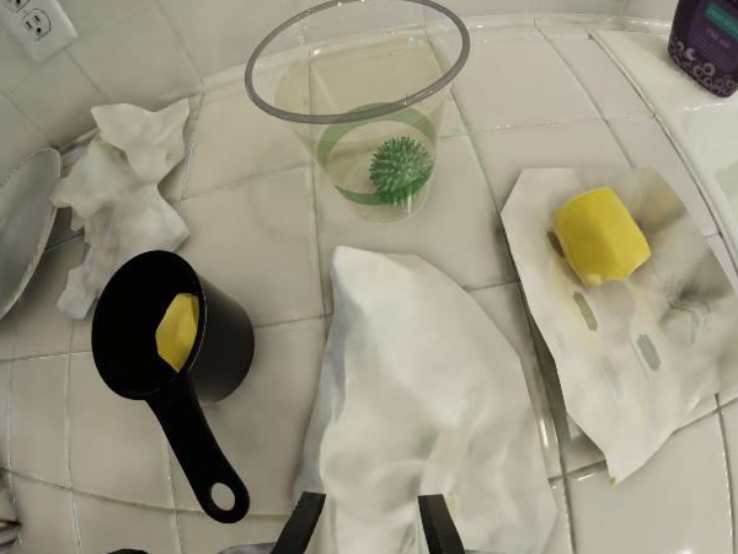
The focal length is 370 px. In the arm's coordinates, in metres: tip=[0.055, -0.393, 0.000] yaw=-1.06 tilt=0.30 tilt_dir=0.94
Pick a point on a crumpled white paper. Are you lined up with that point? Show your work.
Crumpled white paper: pixel (124, 180)
Where the gripper would land: (400, 479)
Gap right in the picture ≈ -0.225 m
Gap up in the picture ≈ 0.195 m
Picture right, in the arm's axes = (cos(yaw), sin(yaw)) = (cos(-1.06), sin(-1.06)) = (0.489, -0.872)
Picture up, in the arm's axes = (-sin(yaw), cos(yaw)) = (0.872, 0.489)
Move = gap right * picture right + gap up * picture up = -0.225 * (0.489, -0.872) + 0.195 * (0.872, 0.489) = (0.060, 0.292) m
Goal = tip + move = (0.055, -0.393) + (0.060, 0.292) = (0.115, -0.101) m
Distance to move = sqrt(0.060^2 + 0.292^2) = 0.298 m
Lined up (within 0.02 m)? 0.298 >= 0.02, so no
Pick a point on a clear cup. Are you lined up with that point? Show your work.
Clear cup: pixel (380, 56)
Where the gripper would land: (400, 479)
Gap right in the picture ≈ -0.002 m
Gap up in the picture ≈ 0.205 m
Picture right, in the arm's axes = (cos(yaw), sin(yaw)) = (cos(-1.06), sin(-1.06)) = (0.489, -0.872)
Picture up, in the arm's axes = (-sin(yaw), cos(yaw)) = (0.872, 0.489)
Move = gap right * picture right + gap up * picture up = -0.002 * (0.489, -0.872) + 0.205 * (0.872, 0.489) = (0.178, 0.102) m
Goal = tip + move = (0.055, -0.393) + (0.178, 0.102) = (0.233, -0.291) m
Distance to move = sqrt(0.178^2 + 0.102^2) = 0.205 m
Lined up (within 0.02 m)? 0.205 >= 0.02, so no
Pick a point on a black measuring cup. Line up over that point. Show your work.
Black measuring cup: pixel (133, 360)
Where the gripper would land: (400, 479)
Gap right in the picture ≈ -0.149 m
Gap up in the picture ≈ 0.050 m
Picture right, in the arm's axes = (cos(yaw), sin(yaw)) = (cos(-1.06), sin(-1.06)) = (0.489, -0.872)
Picture up, in the arm's axes = (-sin(yaw), cos(yaw)) = (0.872, 0.489)
Move = gap right * picture right + gap up * picture up = -0.149 * (0.489, -0.872) + 0.050 * (0.872, 0.489) = (-0.029, 0.154) m
Goal = tip + move = (0.055, -0.393) + (-0.029, 0.154) = (0.026, -0.239) m
Distance to move = sqrt((-0.029)^2 + 0.154^2) = 0.157 m
Lined up before the move (within 0.02 m)? 0.157 >= 0.02, so no
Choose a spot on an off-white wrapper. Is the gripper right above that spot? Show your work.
Off-white wrapper: pixel (618, 397)
Where the gripper would land: (400, 479)
Gap right in the picture ≈ 0.113 m
Gap up in the picture ≈ 0.033 m
Picture right, in the arm's axes = (cos(yaw), sin(yaw)) = (cos(-1.06), sin(-1.06)) = (0.489, -0.872)
Picture up, in the arm's axes = (-sin(yaw), cos(yaw)) = (0.872, 0.489)
Move = gap right * picture right + gap up * picture up = 0.113 * (0.489, -0.872) + 0.033 * (0.872, 0.489) = (0.084, -0.082) m
Goal = tip + move = (0.055, -0.393) + (0.084, -0.082) = (0.139, -0.475) m
Distance to move = sqrt(0.084^2 + (-0.082)^2) = 0.117 m
Lined up (within 0.02 m)? 0.117 >= 0.02, so no
